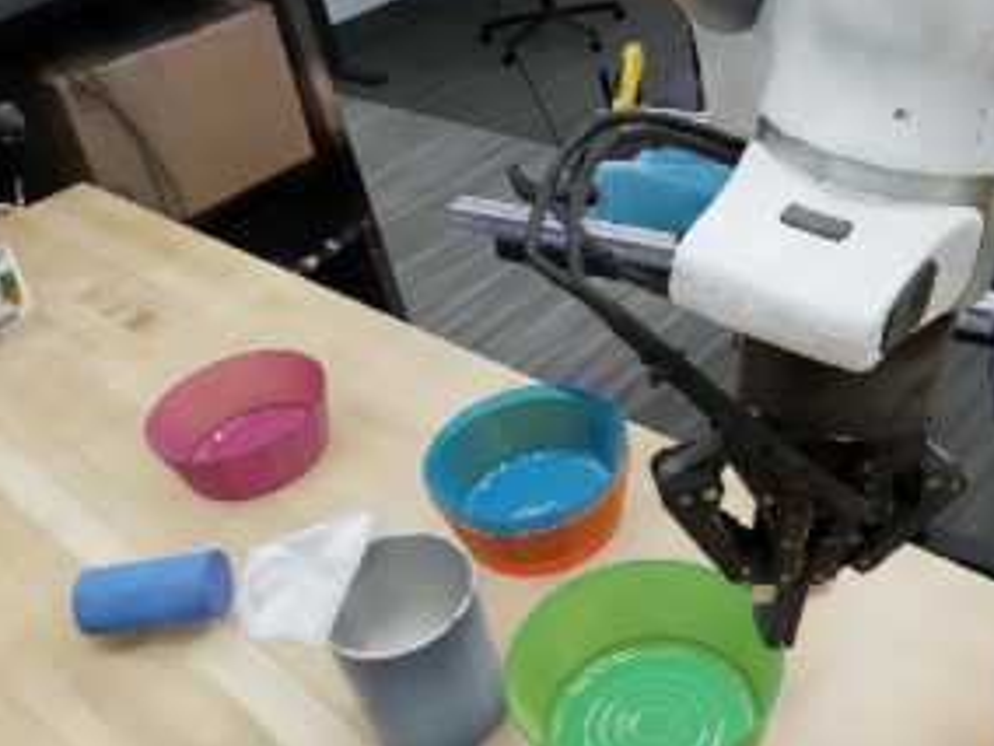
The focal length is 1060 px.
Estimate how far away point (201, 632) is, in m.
0.604
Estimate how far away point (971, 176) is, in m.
0.311
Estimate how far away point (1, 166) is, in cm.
175.1
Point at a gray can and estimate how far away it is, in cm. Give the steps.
Pixel: (418, 625)
Edge pixels: (294, 534), (503, 726)
Span in the image = sqrt((503 - 294)**2 + (726 - 534)**2) = 284 px
Real span ~ 13.9 cm
Distance from the camera = focal length * real span / span in the image = 1060 * 13.9 / 284 = 51.9 cm
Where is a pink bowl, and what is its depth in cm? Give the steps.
Pixel: (218, 415)
Edge pixels: (143, 425), (329, 425)
Span in the image = 329 - 143 = 186 px
Real span ~ 12.4 cm
Distance from the camera = focal length * real span / span in the image = 1060 * 12.4 / 186 = 70.7 cm
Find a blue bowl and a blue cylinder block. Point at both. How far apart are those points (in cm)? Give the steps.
Blue bowl: pixel (561, 443), depth ~ 66.8 cm
Blue cylinder block: pixel (155, 583), depth ~ 58.9 cm
Offset in the image plane ~ 23.1 cm
Depth offset = 66.8 - 58.9 = 7.9 cm
Total distance = sqrt(offset in the image plane**2 + depth offset**2) = sqrt(23.1**2 + 7.9**2) = 24.4 cm
